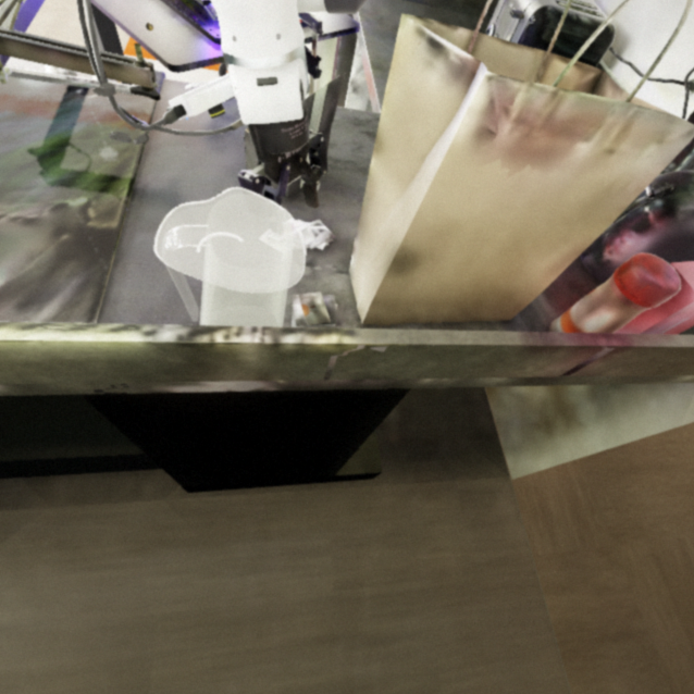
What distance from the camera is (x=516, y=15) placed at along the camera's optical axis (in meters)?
0.917

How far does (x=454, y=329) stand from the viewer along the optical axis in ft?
1.911

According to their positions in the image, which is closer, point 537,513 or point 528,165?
point 528,165

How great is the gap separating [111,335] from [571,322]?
1.996 feet

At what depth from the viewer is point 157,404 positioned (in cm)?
52.4

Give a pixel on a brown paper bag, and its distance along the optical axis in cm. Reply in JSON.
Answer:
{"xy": [500, 151], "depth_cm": 34.7}

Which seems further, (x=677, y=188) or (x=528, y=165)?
(x=677, y=188)

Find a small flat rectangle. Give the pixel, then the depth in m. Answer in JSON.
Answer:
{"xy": [313, 302], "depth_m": 0.509}

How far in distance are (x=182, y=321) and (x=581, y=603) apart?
151.2cm

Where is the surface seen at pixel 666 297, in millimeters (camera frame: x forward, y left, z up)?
(466, -403, 63)

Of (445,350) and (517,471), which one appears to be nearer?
(445,350)

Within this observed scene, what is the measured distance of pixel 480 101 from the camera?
31.1cm

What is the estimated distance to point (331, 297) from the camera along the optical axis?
52.9cm

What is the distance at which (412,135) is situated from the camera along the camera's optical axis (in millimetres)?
413

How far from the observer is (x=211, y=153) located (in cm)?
66.6

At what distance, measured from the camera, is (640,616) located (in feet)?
4.138

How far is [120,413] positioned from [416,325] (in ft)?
1.464

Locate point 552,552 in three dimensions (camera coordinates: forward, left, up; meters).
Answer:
(1.305, -0.706, -0.703)

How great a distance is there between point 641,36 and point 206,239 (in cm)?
123.8

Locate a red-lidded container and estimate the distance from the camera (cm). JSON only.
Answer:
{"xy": [655, 280], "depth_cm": 46.3}
